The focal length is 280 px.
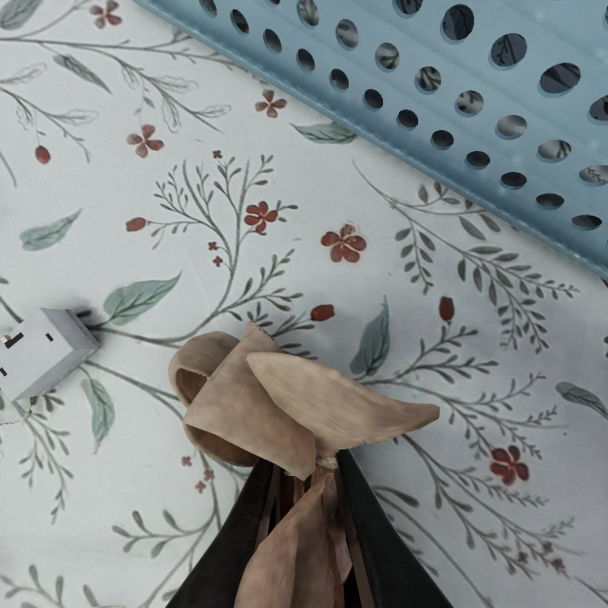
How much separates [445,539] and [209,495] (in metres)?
0.088

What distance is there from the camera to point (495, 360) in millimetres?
108

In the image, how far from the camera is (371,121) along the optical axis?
0.112 m

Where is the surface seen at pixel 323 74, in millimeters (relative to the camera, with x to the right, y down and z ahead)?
(7, -87, 105)

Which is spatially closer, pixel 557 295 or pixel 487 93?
pixel 487 93

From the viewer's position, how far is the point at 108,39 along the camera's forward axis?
0.120m

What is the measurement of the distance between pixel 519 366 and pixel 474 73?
0.101 meters

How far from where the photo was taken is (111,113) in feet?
0.382

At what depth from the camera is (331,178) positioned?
0.377 ft

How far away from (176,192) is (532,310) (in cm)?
15.2

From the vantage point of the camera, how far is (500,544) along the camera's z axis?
0.101 m

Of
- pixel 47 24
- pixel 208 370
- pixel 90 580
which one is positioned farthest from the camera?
pixel 47 24

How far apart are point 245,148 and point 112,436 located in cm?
12.5

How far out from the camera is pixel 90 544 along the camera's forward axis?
3.91 inches

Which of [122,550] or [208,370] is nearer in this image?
[208,370]

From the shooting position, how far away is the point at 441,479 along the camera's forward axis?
103mm

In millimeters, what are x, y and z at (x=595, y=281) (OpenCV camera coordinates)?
(118, -9, 112)
